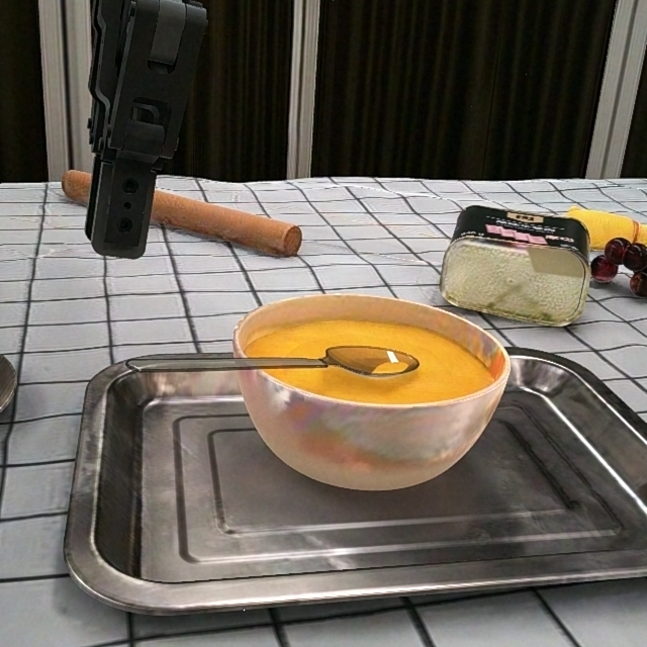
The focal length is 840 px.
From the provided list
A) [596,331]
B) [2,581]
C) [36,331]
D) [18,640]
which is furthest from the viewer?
[596,331]

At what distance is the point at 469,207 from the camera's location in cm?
60.8

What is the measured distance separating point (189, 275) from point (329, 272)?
98 millimetres

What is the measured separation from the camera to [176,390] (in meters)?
0.415

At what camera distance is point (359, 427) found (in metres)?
0.305

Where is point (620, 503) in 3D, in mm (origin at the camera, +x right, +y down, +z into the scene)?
(126, 77, 356)

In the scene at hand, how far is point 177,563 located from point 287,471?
0.238ft

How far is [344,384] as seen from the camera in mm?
347

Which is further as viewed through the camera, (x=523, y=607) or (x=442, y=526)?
(x=442, y=526)

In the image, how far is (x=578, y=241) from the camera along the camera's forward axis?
0.547 meters

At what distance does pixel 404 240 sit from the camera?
27.27 inches

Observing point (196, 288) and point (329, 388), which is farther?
point (196, 288)

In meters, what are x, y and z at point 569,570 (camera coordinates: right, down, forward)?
(0.085, 0.086, 0.289)

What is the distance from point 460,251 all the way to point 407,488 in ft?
0.729

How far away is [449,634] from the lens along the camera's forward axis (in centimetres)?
27.9

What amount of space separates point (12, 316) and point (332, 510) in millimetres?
260

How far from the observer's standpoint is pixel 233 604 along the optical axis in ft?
0.865
